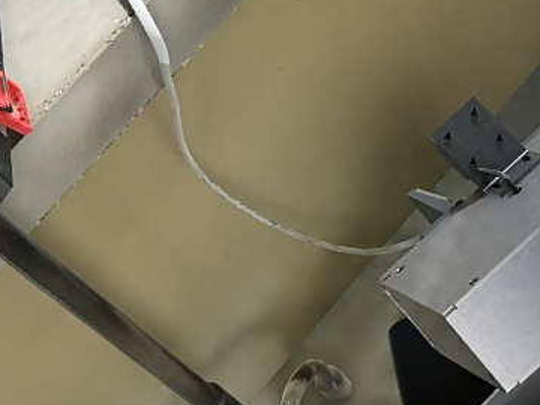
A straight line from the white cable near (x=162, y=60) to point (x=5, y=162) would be 12.1 cm long.
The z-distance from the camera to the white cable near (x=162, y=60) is 89.4 cm.
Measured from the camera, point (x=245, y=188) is 114.4 cm away.
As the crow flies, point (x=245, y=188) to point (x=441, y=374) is 23.3 cm.
